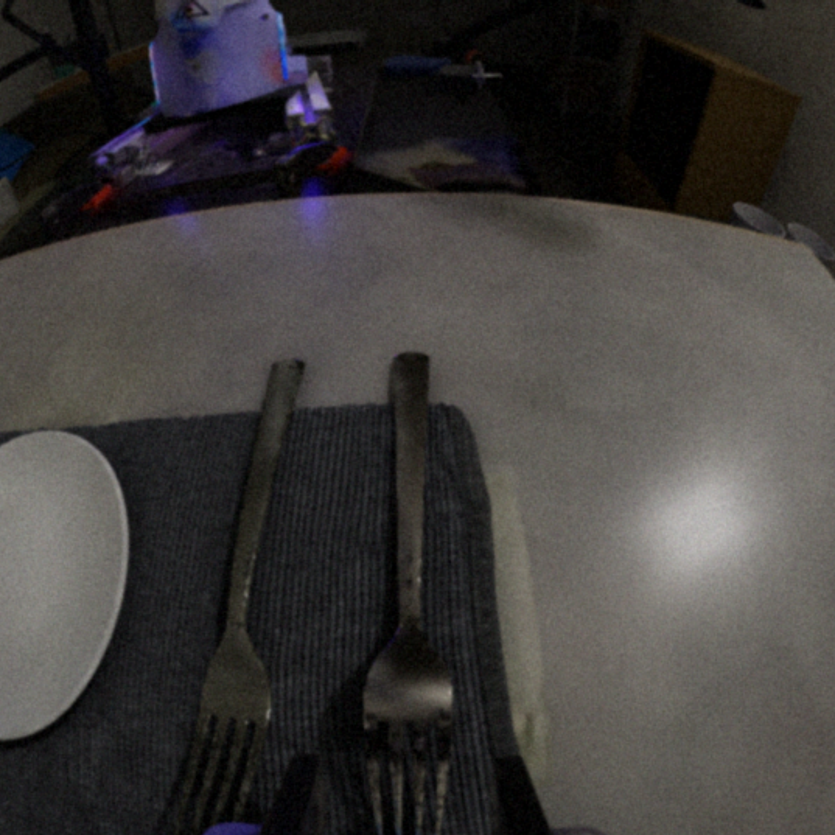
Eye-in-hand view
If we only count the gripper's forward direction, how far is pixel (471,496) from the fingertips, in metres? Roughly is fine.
That'd be 0.08 metres.
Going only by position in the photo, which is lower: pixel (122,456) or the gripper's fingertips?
The gripper's fingertips are lower in the photo.
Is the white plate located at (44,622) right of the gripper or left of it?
Going by the photo, left.
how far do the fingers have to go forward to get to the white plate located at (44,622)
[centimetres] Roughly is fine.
Close to 4 centimetres.
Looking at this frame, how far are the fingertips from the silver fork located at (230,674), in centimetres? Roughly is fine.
It's 7 centimetres.
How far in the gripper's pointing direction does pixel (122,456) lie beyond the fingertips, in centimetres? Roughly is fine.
Looks like 9 centimetres.
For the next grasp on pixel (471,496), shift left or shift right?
Looks like right.
